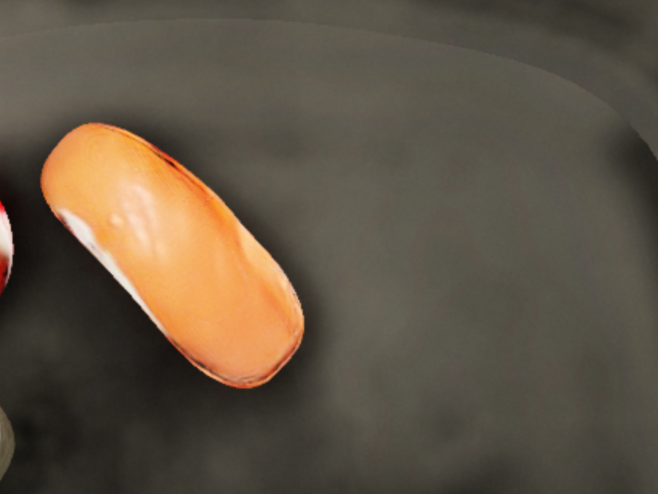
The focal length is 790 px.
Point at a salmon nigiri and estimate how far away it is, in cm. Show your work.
Position in the image: (263, 328)
Opposite edges: (70, 132), (283, 366)
Size in the image = sqrt((283 - 70)^2 + (366 - 132)^2) = 316 px
True size ≈ 6.4 cm
Distance from the camera = focal length * true size / size in the image = 790 * 6.4 / 316 = 16.0 cm
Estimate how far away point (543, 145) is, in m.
0.171
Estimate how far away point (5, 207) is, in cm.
17.3
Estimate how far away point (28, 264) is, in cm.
17.4
